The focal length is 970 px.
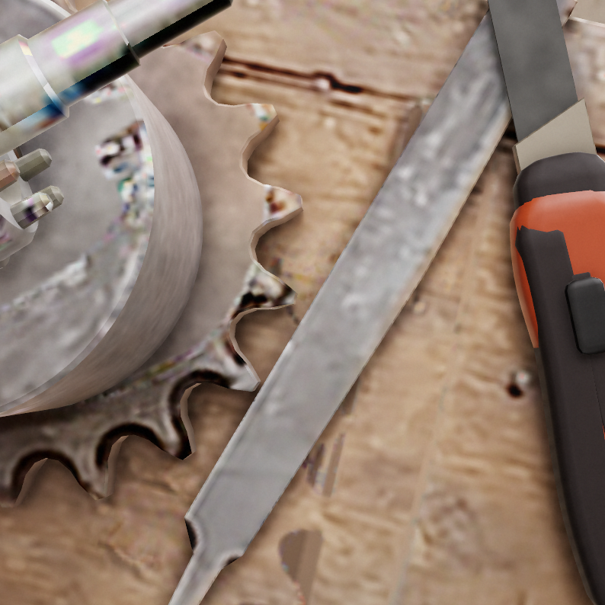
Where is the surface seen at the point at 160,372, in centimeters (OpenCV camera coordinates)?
(-3.9, 1.9, 26.4)

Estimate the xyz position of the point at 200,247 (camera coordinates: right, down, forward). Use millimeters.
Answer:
(-28, -15, 262)

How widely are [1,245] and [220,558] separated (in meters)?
0.125

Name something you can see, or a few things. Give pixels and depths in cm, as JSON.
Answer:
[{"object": "grey flat file", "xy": [306, 385], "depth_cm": 26.6}]

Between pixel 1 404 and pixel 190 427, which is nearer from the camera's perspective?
pixel 1 404

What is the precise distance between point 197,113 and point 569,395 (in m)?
0.125

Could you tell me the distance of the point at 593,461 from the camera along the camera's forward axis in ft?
0.818

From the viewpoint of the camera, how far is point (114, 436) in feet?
0.865

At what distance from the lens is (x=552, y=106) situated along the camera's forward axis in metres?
0.263

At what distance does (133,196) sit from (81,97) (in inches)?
1.17

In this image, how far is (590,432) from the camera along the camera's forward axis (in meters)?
0.250

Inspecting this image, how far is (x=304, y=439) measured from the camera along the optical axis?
26.6 centimetres

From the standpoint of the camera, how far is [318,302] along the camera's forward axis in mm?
268

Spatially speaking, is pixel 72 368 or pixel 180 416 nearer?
pixel 72 368

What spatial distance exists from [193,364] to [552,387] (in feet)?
0.312

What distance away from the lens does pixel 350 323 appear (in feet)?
0.875

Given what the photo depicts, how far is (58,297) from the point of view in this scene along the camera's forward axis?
20.5 centimetres

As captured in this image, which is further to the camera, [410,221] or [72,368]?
[410,221]
